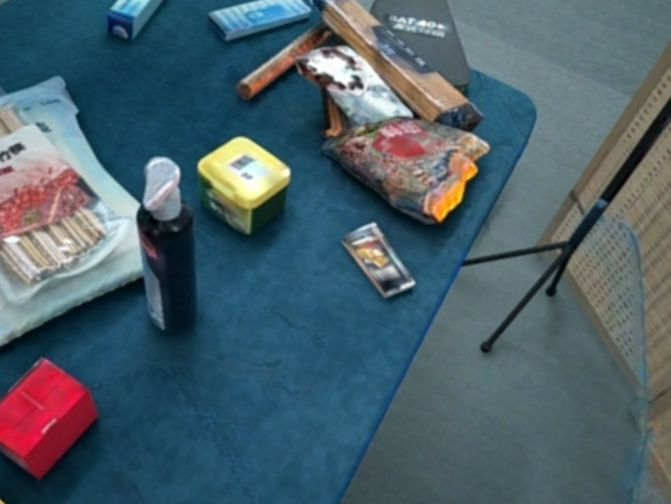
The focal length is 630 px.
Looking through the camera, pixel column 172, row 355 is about 58.9 cm away.
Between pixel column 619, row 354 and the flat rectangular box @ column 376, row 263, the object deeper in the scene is pixel column 619, row 354.
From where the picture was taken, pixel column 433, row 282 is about 68.9 cm away.
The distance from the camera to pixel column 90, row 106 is 77.3 cm.
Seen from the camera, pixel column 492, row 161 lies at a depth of 82.7 cm.
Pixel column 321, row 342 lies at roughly 62.2 cm from the camera.
